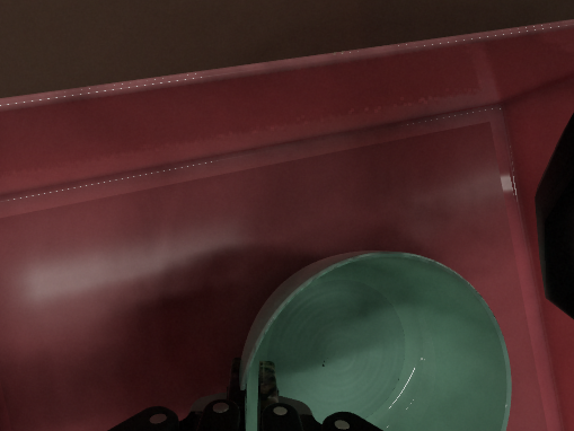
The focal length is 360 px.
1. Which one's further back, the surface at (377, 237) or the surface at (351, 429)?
The surface at (377, 237).
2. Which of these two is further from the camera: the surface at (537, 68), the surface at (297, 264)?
The surface at (297, 264).
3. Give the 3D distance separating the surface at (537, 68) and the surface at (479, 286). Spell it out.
Thirteen centimetres.
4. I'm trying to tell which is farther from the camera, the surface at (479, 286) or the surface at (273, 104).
The surface at (479, 286).
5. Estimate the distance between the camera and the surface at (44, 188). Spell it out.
Sixteen centimetres.
